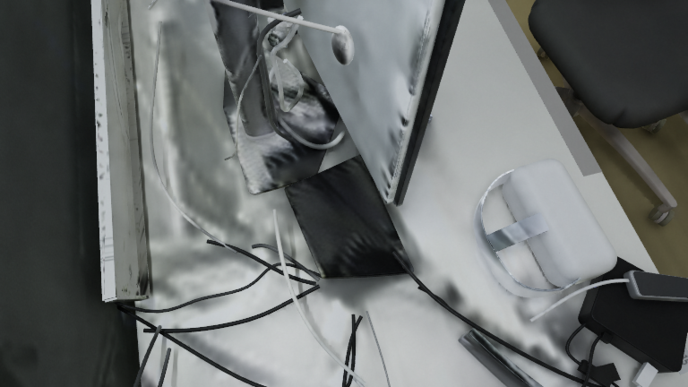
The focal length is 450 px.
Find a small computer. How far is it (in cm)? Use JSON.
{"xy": [647, 341], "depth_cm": 60.1}
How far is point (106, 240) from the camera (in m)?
0.574
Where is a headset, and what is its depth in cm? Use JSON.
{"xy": [578, 233], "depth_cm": 62.2}
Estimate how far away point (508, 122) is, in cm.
79.1
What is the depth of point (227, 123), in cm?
77.6
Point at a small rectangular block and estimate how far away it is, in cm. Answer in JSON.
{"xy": [666, 288], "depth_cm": 61.1}
